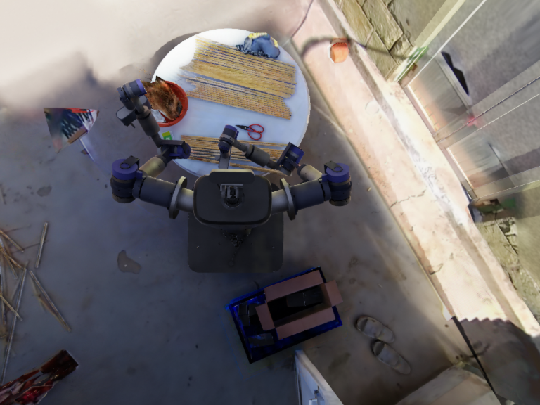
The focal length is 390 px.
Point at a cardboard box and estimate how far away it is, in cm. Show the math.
Location: (318, 313)
Edge pixels: (259, 318), (338, 289)
Apparent span = sqrt((338 - 259)^2 + (318 - 289)^2) = 84 px
Physical span ≈ 52.4 cm
Distance from the camera = focal length * physical span / apparent span = 390 * 52.4 / 84 = 243.3 cm
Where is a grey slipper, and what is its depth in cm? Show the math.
Location: (385, 335)
Edge pixels: (356, 320), (394, 339)
Apparent span = sqrt((394 - 356)^2 + (339 - 320)^2) = 42 px
Physical span ≈ 29.2 cm
Distance from the camera = focal length * physical span / apparent span = 390 * 29.2 / 42 = 271.1 cm
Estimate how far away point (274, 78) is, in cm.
222.3
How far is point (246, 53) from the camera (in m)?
2.230
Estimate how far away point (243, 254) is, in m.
2.354
